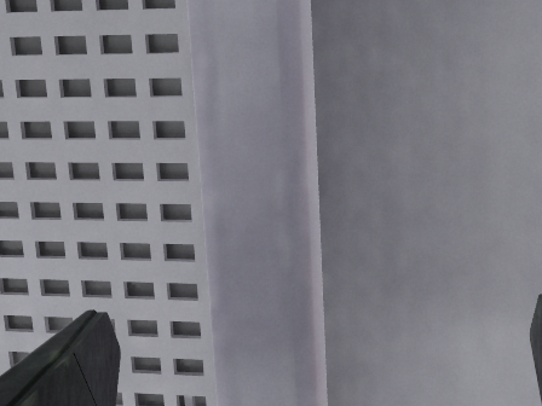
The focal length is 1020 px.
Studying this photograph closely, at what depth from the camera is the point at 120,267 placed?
285 mm

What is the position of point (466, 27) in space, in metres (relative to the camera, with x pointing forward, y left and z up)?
(0.250, -0.048, 0.043)

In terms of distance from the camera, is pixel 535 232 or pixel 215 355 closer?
pixel 215 355

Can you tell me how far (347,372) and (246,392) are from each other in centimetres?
12.0

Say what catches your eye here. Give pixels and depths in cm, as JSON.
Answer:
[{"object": "white plastic basket", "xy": [252, 261], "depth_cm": 16.0}]

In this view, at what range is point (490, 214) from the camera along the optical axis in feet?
0.856

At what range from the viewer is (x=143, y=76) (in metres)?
0.269

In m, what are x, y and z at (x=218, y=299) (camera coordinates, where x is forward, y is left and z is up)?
(0.163, 0.008, -0.015)

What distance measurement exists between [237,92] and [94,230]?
0.458 ft

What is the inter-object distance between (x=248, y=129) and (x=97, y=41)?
126 millimetres

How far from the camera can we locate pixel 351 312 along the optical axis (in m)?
0.277

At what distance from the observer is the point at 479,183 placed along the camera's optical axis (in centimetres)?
26.0

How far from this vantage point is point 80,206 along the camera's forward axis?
28.9 cm

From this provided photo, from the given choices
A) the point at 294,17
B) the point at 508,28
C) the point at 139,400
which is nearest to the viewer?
the point at 294,17

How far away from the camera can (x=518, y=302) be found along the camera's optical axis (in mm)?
265

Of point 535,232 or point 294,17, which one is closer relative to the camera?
point 294,17

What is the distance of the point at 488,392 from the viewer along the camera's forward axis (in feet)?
0.898

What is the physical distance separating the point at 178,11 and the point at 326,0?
3.8 centimetres
